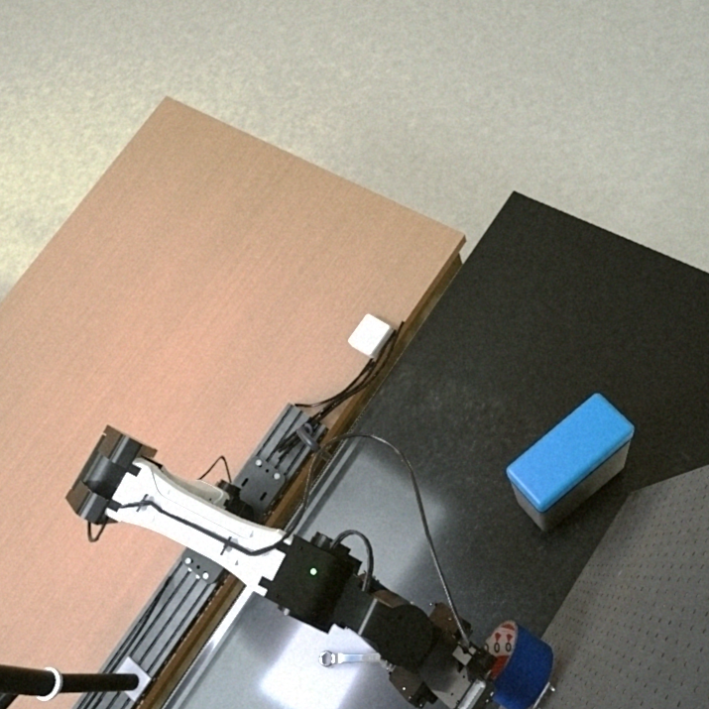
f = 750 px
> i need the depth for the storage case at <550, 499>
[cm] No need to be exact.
88 centimetres
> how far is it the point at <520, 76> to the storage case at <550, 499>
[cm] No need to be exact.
175 centimetres
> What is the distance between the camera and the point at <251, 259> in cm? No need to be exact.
139 centimetres
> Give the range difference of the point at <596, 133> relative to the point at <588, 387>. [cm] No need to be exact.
102 centimetres
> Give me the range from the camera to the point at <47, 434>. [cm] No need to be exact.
137 centimetres
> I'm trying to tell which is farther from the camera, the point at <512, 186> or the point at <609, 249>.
the point at <512, 186>
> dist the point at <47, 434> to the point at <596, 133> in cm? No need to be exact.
166 centimetres
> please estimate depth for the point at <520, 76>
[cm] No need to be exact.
228 centimetres
